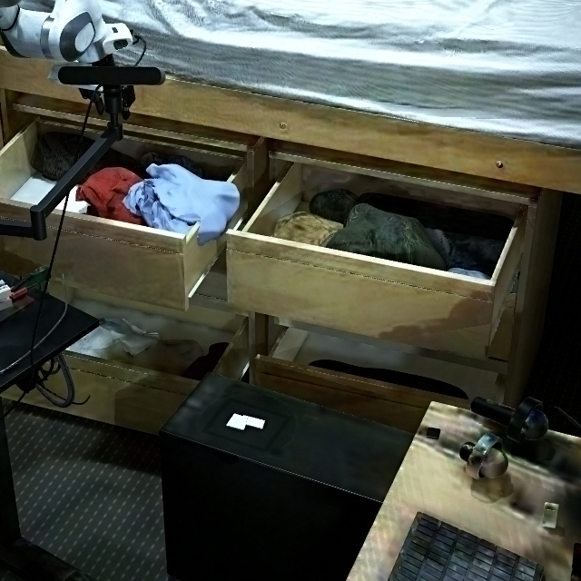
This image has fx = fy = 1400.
- Is the point at (36, 97) more distant from the camera than 7 metres?
- no
- Is the blue shirt located at (181, 196) more distant from the camera than 1.8 metres?
- yes
- Is the point at (428, 276) more distant from the camera than 2 metres?
- yes
- Is the point at (551, 570) more distant from the camera than 1 metre?
- yes
- Is the point at (51, 171) more distant from the camera than 2 metres?
- yes
- Is the point at (74, 127) more distant from the camera than 3 metres?
- yes
- Judging from the image, how far is the blue shirt located at (181, 196) from the point at (290, 316), in m? Answer in a sentence.
- A straight line from the blue shirt located at (181, 196) to the point at (290, 316) would be 0.39 metres long.
